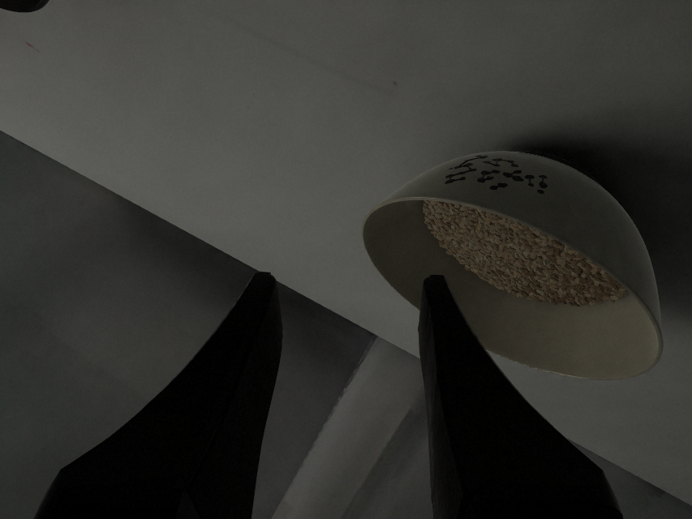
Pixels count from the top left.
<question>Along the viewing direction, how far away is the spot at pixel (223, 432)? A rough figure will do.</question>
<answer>10 centimetres.</answer>
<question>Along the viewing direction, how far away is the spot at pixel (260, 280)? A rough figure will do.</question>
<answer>14 centimetres.</answer>
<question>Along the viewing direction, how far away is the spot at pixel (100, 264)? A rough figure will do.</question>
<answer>69 centimetres.</answer>
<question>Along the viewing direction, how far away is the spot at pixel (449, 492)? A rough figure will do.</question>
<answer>9 centimetres.</answer>
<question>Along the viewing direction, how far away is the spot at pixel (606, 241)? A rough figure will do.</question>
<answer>15 centimetres.</answer>
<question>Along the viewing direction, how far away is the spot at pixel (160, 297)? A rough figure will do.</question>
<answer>66 centimetres.</answer>
